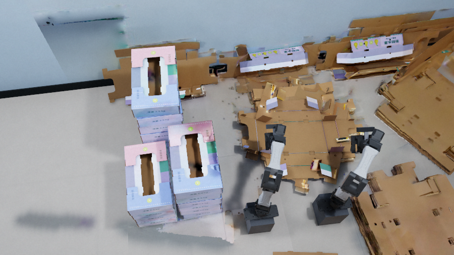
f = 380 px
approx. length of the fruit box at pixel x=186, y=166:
0.41 m
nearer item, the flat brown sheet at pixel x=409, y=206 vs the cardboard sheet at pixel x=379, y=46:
The flat brown sheet
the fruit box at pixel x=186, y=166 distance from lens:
2.02 m
